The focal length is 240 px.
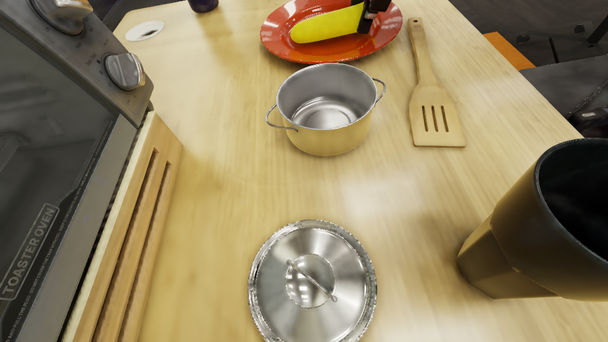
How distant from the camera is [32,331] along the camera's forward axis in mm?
147

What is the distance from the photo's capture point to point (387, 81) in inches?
14.54

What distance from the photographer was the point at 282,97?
0.310 m

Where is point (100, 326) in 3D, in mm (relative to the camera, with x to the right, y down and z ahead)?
(-161, 123, 191)

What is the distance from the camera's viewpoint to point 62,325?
164 millimetres

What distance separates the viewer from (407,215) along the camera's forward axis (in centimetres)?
25.1

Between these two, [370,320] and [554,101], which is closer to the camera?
[370,320]

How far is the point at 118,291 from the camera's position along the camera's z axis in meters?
0.206

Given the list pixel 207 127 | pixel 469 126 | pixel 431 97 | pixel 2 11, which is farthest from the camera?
pixel 207 127

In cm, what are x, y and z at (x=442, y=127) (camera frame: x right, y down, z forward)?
(17.2, -5.4, 30.2)

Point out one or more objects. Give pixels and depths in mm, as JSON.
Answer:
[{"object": "silver pot lid", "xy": [303, 268], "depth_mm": 232}, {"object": "wooden slotted spatula", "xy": [429, 90], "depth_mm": 335}, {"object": "metal pot", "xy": [331, 91], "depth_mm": 355}]

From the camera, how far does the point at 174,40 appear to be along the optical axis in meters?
0.529

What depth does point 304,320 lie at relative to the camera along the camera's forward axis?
20.5cm

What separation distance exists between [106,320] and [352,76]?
353 mm

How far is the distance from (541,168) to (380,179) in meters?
0.143

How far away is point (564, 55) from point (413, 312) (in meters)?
1.987

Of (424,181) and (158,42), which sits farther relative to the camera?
(158,42)

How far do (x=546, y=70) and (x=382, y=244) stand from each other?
0.526 m
